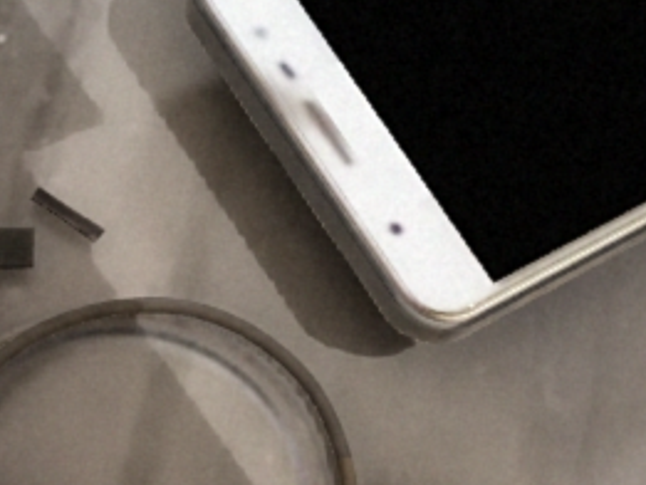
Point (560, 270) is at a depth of 31.0cm.
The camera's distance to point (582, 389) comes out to 32.7cm.
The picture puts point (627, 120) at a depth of 32.1cm.
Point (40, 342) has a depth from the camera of 31.0cm.
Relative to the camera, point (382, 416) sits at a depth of 31.8cm.
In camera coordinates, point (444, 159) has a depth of 31.1cm.
